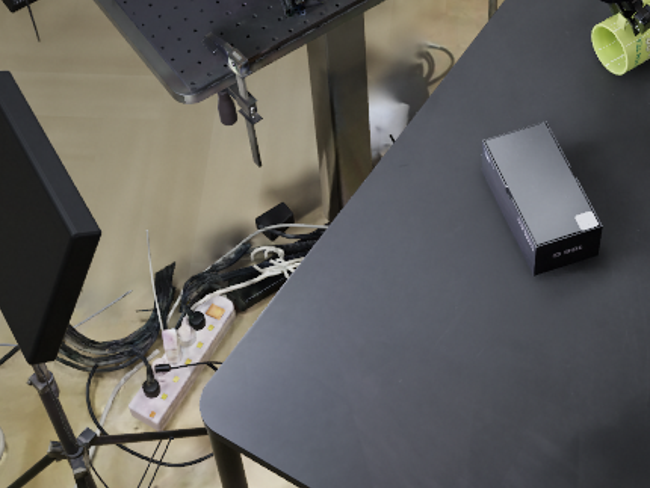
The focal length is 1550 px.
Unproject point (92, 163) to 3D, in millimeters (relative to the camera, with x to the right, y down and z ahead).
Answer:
(-490, -169, 3280)

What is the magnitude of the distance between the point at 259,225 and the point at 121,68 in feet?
1.847

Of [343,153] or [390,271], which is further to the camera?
[343,153]

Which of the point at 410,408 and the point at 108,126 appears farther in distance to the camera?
the point at 108,126

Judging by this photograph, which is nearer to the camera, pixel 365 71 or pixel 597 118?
pixel 597 118

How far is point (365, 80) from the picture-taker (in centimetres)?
276.3

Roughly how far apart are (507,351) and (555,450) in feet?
0.533

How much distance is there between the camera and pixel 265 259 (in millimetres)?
3121

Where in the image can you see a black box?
(575, 245)

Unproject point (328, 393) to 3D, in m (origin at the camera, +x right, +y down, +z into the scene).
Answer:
(0.005, 0.204, 2.116)

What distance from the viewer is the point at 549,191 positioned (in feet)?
7.174

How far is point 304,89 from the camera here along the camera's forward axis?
11.008 ft

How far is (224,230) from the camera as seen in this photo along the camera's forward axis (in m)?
3.166

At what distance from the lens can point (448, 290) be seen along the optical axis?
219.4cm

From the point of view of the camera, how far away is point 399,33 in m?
3.426

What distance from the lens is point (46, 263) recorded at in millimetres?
1858

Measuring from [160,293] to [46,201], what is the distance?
1245mm

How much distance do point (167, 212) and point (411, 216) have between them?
1.036 meters
